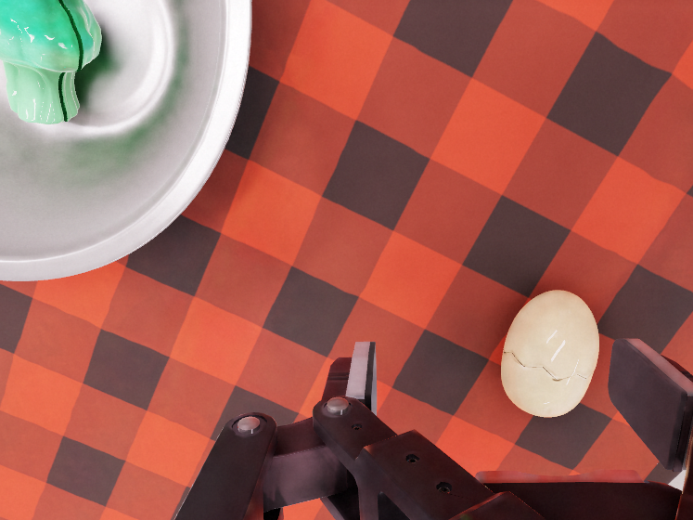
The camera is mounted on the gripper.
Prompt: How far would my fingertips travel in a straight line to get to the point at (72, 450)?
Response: About 275 millimetres

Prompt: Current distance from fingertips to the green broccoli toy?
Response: About 216 millimetres

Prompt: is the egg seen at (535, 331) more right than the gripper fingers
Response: Yes

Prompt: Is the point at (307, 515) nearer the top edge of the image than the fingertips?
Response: No

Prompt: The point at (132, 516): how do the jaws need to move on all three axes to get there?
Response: Left 198 millimetres / down 165 millimetres / forward 100 millimetres

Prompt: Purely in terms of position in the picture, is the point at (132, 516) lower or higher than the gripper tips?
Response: Lower

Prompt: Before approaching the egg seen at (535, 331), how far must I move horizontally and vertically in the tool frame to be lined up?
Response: Right 36 millimetres / down 17 millimetres

